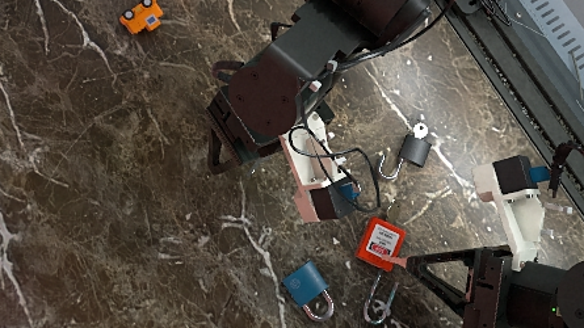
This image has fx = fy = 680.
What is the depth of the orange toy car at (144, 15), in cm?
76.9
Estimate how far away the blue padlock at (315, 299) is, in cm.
70.3
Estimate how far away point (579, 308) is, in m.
0.462
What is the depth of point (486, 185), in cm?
59.0
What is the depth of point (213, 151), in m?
0.637
